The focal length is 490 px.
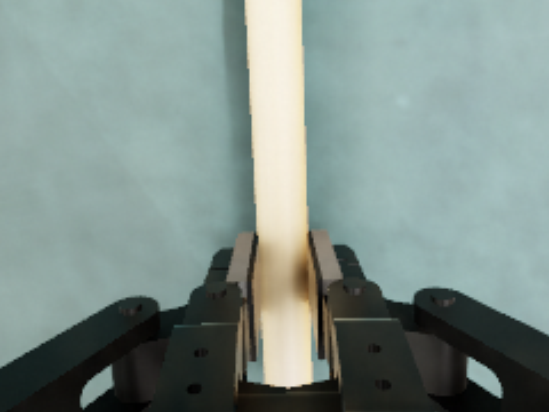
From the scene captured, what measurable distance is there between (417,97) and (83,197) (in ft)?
0.392

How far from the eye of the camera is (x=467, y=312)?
0.104 meters

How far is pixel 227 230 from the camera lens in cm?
17.5

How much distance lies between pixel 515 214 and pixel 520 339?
0.093m

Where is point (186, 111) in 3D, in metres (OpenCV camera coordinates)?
(-0.030, -0.033, 0.161)

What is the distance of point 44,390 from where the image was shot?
0.284 feet

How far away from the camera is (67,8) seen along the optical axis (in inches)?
5.85

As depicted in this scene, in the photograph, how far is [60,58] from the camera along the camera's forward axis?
0.154 m

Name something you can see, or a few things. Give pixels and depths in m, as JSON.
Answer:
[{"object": "drumstick", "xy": [284, 317], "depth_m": 0.152}]

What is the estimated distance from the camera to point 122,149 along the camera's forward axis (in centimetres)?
16.4

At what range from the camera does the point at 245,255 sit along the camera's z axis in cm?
13.8

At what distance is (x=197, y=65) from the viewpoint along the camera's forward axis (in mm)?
156

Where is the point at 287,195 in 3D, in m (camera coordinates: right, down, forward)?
(0.003, -0.004, 0.140)
